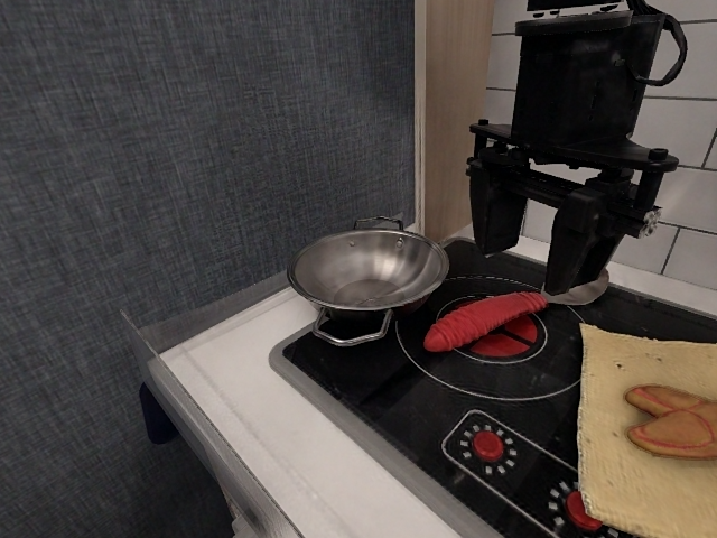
Estimate the distance between the camera and the silver metal wok at column 353, row 290.
265 mm
Determine whether the orange toy at column 696, row 439 is located at a distance greater than 200 mm from the camera. (Y/N)
N
Depth reading at the spoon at column 489, row 317?
210 mm
The orange toy at column 696, row 439 from the spoon at column 489, row 317, distance?
94 mm
